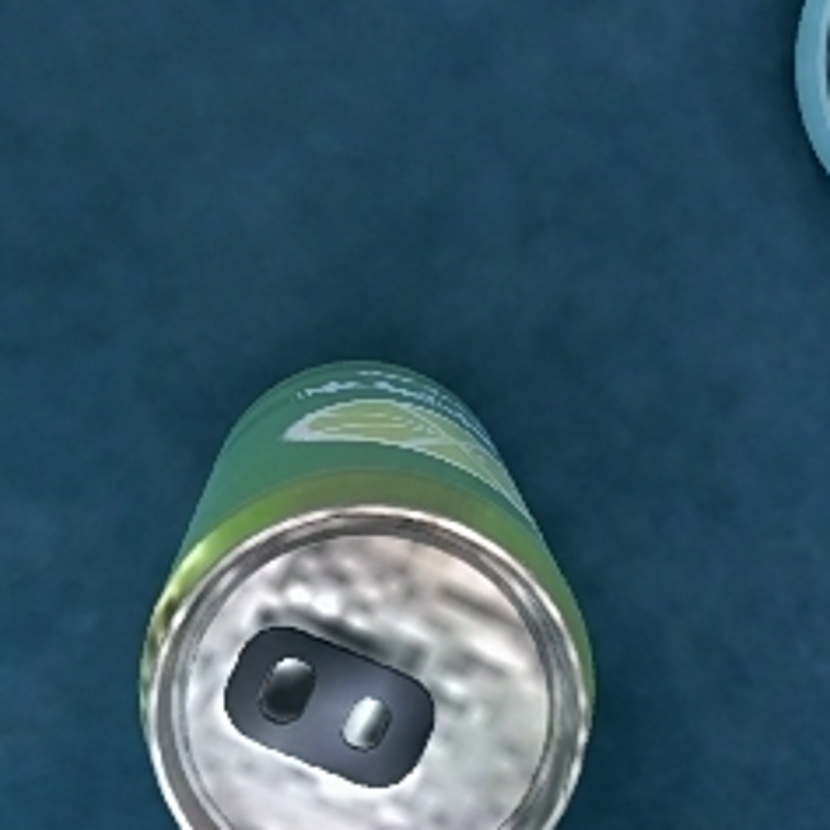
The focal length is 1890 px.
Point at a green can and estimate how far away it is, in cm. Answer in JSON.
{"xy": [422, 733], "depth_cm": 22.5}
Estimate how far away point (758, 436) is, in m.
0.358
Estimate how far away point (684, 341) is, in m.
0.354
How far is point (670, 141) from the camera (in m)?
0.344
